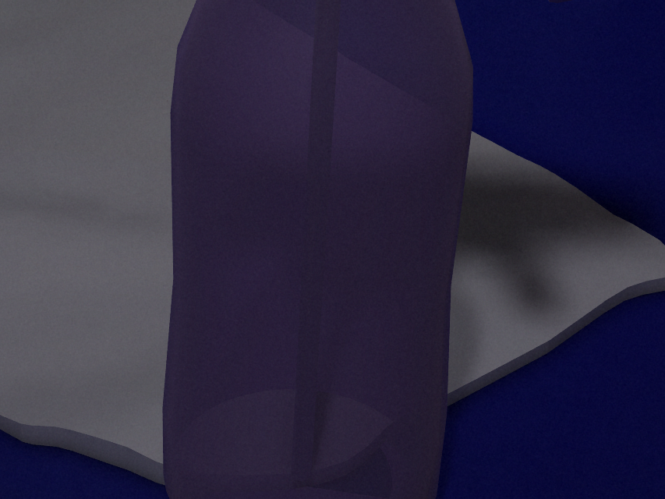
What's the camera depth reading for the spot at pixel (534, 321)? Spell it out.
Answer:
three hundred forty-one millimetres
The spot at pixel (553, 306): more than 160 millimetres from the lens or not?
Answer:
yes
what's the real distance the spot at pixel (154, 34) to the spot at pixel (61, 79)
Spell it out.
Answer:
thirty-six millimetres
How far is the spot at pixel (61, 79) from where the picture was taken? Spell it out.
Answer:
four hundred ten millimetres
Along the viewing direction, how far away is the spot at pixel (158, 384)? Spell it out.
Answer:
three hundred nineteen millimetres
What's the depth of the spot at pixel (154, 34) in this frame? Spell it out.
Answer:
four hundred thirty-three millimetres
I want to know how far the spot at pixel (158, 384) is from the spot at pixel (534, 321). Spell it out.
Answer:
eighty-six millimetres
